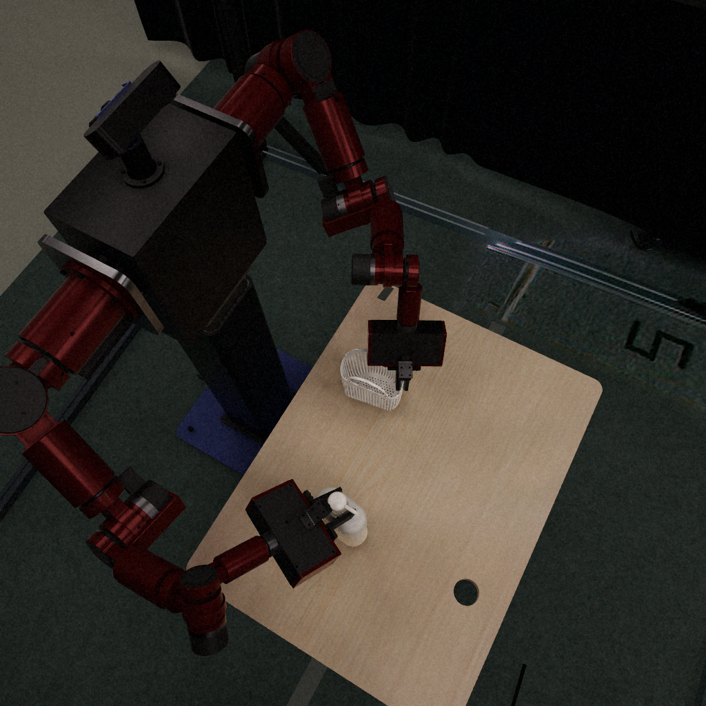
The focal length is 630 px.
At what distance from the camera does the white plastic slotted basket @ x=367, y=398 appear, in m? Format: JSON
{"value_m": 1.3}
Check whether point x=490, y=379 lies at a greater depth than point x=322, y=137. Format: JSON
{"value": true}
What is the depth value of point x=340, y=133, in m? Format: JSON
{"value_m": 1.2}
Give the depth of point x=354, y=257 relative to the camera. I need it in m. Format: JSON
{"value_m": 1.1}
